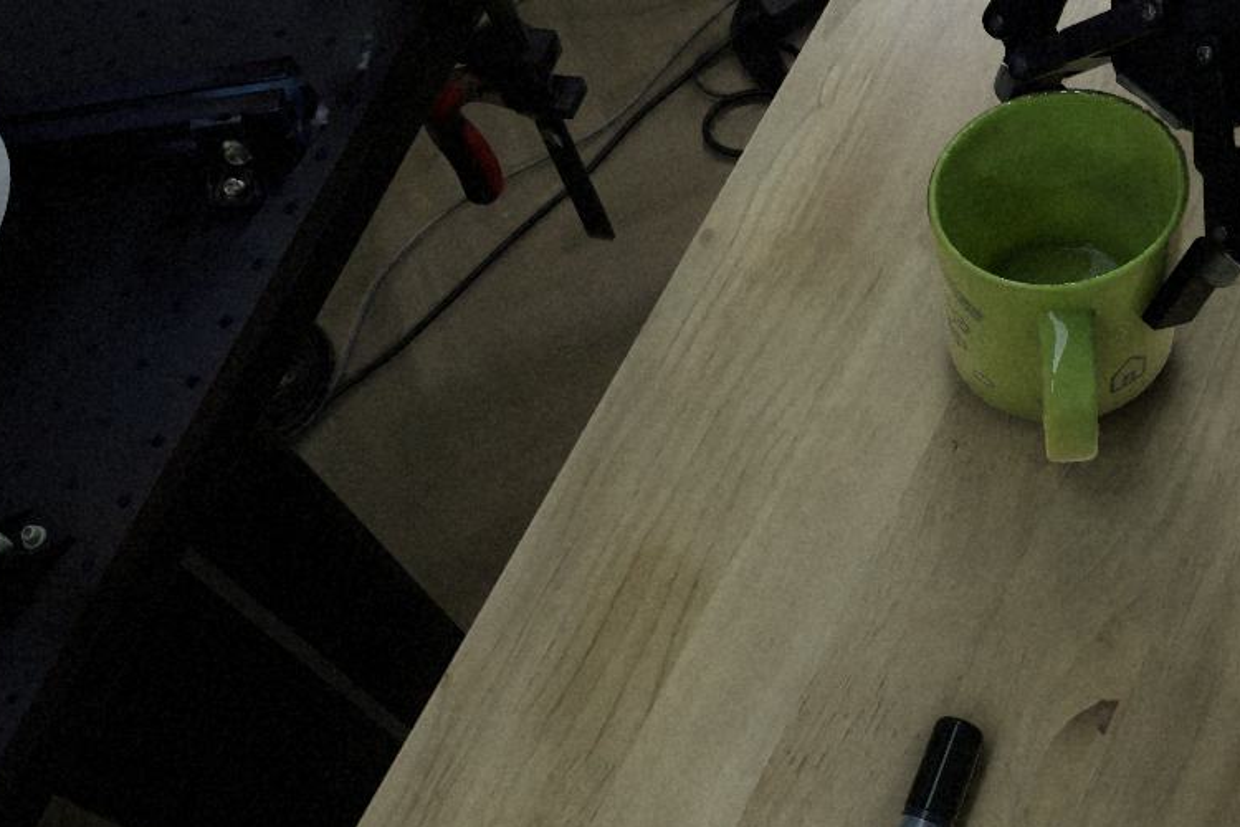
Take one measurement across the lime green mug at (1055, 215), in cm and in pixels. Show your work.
Actual span ≈ 12.4 cm
Edge pixels: (1032, 420), (1070, 87)
Span in pixels = √((1070 - 1032)² + (420 - 87)²) = 335 px
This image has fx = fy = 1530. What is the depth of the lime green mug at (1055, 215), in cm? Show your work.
Depth = focal length × actual span / span in pixels = 1530 × 12.4 / 335 = 56.6 cm
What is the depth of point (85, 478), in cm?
64.2
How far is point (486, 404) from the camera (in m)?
1.517
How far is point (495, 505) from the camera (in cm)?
146.2
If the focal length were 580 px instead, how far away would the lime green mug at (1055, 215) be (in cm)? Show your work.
Depth = focal length × actual span / span in pixels = 580 × 12.4 / 335 = 21.5 cm
